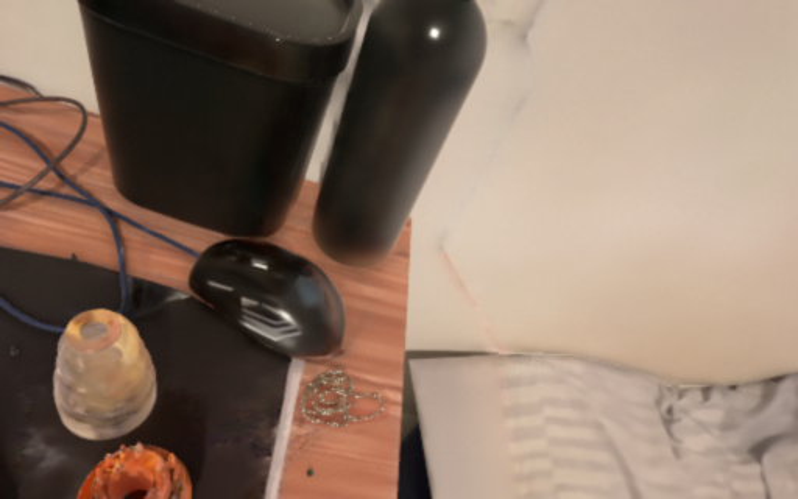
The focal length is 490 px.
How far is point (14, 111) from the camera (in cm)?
43.6
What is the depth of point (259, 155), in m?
0.353
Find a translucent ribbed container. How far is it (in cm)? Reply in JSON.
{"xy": [111, 356], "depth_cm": 25.0}
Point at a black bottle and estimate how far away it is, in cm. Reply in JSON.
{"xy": [438, 42], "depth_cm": 29.7}
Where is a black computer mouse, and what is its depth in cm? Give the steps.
Pixel: (264, 278)
Opposite edges: (207, 249), (342, 339)
Apparent span = sqrt((342 - 207)**2 + (339 - 249)**2) = 162 px
Actual span ~ 12.4 cm
Distance from the camera = focal length * actual span / apparent span = 490 * 12.4 / 162 = 37.5 cm
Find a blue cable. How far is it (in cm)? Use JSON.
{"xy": [119, 250], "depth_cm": 37.2}
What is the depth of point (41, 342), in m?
0.316
